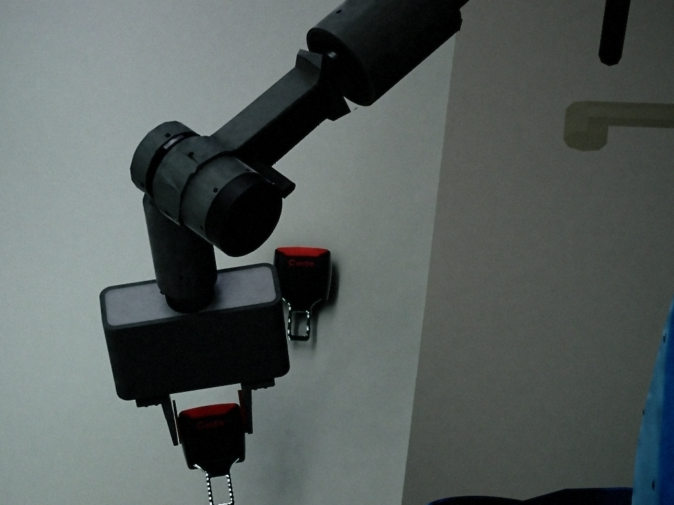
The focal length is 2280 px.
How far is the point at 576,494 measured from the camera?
8.010ft

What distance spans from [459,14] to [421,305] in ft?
1.360

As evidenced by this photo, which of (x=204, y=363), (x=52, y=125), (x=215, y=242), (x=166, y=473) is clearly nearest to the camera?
(x=215, y=242)

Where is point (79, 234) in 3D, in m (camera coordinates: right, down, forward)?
(-0.233, -0.016, 2.060)

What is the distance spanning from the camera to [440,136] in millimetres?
2100

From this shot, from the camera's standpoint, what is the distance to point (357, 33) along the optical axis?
1642 millimetres

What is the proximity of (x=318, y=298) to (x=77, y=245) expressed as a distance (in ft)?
0.742

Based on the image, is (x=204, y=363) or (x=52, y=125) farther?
(x=52, y=125)

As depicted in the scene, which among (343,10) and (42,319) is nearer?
(343,10)

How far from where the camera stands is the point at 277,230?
6.760 feet

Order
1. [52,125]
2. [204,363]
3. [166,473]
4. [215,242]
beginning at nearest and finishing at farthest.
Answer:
[215,242] → [204,363] → [166,473] → [52,125]

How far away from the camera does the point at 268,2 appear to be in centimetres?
216.0

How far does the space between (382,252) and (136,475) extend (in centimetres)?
30.0

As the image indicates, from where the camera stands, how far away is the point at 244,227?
1589 mm

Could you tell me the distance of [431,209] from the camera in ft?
6.786

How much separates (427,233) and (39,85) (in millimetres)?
390

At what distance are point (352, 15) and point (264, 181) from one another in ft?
0.500

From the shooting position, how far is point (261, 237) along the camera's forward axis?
5.277 feet

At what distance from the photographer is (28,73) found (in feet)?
6.987

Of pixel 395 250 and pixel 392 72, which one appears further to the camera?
pixel 395 250

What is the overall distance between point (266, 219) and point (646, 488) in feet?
1.061

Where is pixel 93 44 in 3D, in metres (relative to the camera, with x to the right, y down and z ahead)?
(-0.229, -0.196, 2.143)

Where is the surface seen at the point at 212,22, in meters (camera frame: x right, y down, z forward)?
(-0.118, -0.217, 2.152)
